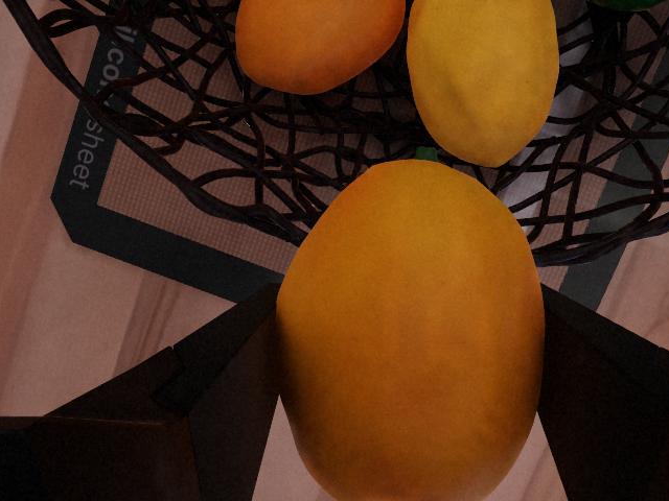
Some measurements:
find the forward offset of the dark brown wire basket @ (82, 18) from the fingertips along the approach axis 10.0 cm.
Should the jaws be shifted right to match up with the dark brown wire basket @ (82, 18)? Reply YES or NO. NO.
